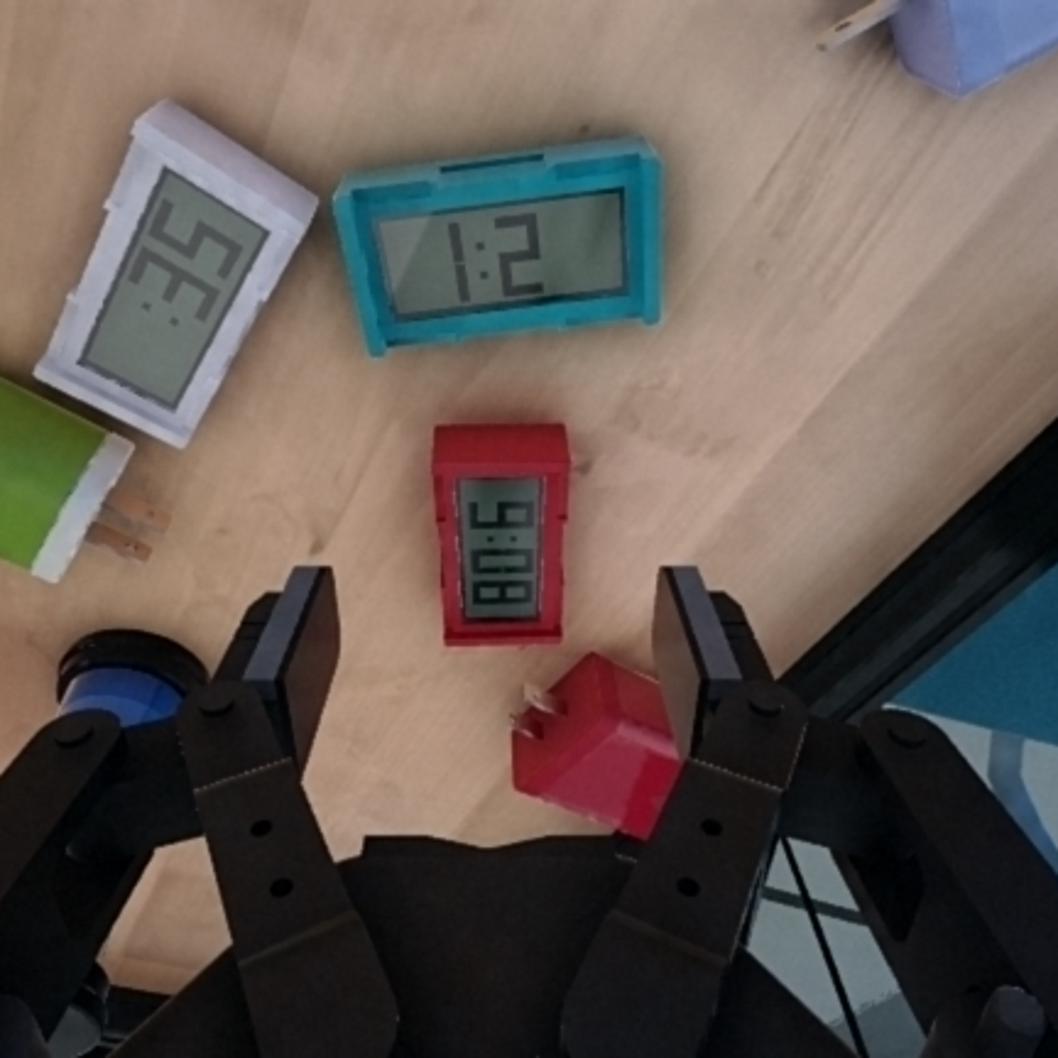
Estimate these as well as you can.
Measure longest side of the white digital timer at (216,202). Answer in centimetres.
I make the white digital timer at (216,202) about 6.4 centimetres.
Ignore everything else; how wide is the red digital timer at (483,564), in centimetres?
That'd be about 3.2 centimetres.
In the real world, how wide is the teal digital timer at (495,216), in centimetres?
Something like 3.5 centimetres.
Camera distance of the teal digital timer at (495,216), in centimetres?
16.2 centimetres from the camera.
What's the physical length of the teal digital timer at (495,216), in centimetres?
It measures roughly 6.2 centimetres.
